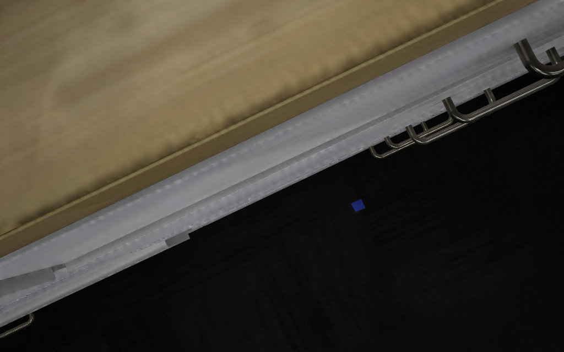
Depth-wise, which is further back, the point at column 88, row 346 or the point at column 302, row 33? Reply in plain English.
It would be the point at column 88, row 346.
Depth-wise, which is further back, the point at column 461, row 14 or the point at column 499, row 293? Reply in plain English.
It would be the point at column 499, row 293.
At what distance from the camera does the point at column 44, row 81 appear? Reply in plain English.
179 millimetres or so.
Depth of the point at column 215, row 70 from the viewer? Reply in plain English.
About 177 millimetres.
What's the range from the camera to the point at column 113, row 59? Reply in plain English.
Approximately 179 millimetres.
